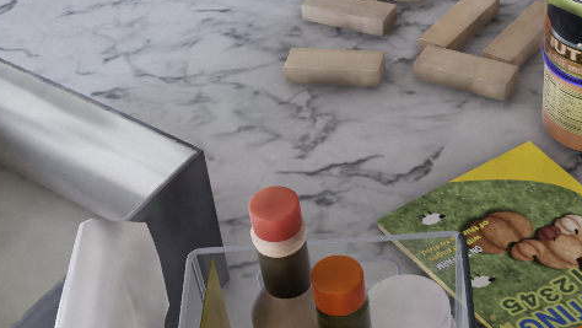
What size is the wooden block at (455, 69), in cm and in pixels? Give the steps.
Actual span ≈ 7.8 cm
Endpoints: (416, 59), (515, 84)
Span in the image = sqrt((515 - 416)^2 + (84 - 59)^2) = 102 px
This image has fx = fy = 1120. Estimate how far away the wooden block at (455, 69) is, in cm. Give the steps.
Distance from the camera = focal length * actual span / span in the image = 1120 * 7.8 / 102 = 85.6 cm
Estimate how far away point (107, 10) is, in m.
0.984
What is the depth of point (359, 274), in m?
0.493
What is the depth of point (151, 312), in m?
0.533
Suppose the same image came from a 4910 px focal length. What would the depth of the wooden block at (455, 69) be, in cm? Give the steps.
Distance from the camera = focal length * actual span / span in the image = 4910 * 7.8 / 102 = 375.5 cm
